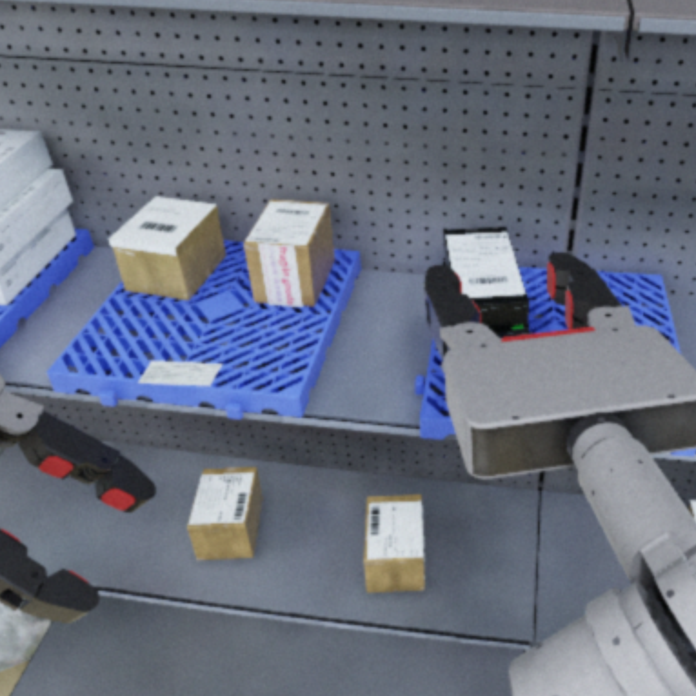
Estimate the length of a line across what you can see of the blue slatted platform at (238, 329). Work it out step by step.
True size ~ 30.7 cm
Endpoints: (91, 318), (334, 337)
Apparent size = sqrt((334 - 91)**2 + (337 - 318)**2) = 244 px
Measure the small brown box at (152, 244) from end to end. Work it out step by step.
True size ~ 15.6 cm
Endpoints: (109, 239), (226, 255)
Apparent size = sqrt((226 - 109)**2 + (255 - 239)**2) = 118 px
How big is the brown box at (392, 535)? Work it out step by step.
True size ~ 14.1 cm
Endpoints: (391, 496), (395, 590)
Apparent size = sqrt((395 - 391)**2 + (590 - 496)**2) = 94 px
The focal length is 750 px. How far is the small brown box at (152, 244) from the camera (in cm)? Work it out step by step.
Distance = focal length * true size / apparent size = 750 * 15.6 / 118 = 99.2 cm
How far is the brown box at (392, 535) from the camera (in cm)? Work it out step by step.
Distance = focal length * true size / apparent size = 750 * 14.1 / 94 = 112.5 cm
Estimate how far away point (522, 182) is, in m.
0.970
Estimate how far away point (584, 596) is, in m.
1.171
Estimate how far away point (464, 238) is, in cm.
94.4
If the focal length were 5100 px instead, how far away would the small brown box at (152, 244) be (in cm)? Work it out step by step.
Distance = focal length * true size / apparent size = 5100 * 15.6 / 118 = 674.2 cm
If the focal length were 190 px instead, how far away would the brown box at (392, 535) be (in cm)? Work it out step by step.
Distance = focal length * true size / apparent size = 190 * 14.1 / 94 = 28.5 cm
